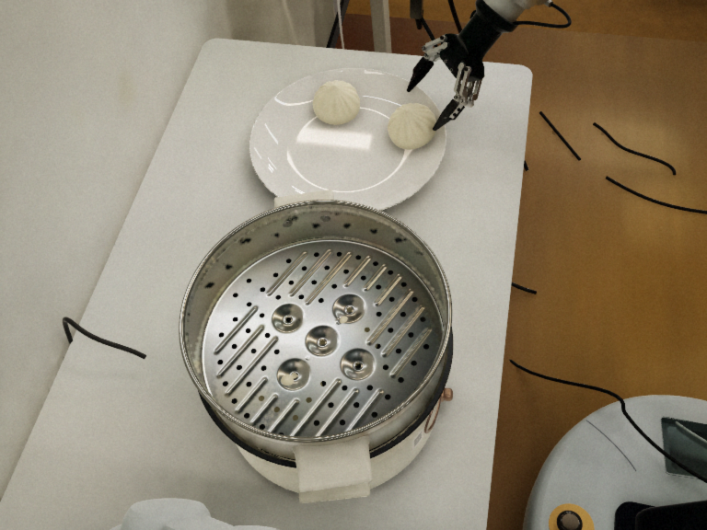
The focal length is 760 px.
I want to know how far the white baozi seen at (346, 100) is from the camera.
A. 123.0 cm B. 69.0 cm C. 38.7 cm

A. 123.0 cm

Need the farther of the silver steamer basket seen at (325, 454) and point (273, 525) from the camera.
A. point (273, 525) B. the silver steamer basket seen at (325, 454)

A. point (273, 525)

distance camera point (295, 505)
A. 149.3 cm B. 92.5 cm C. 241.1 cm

B. 92.5 cm

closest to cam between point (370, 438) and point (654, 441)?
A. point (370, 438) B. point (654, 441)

A. point (370, 438)

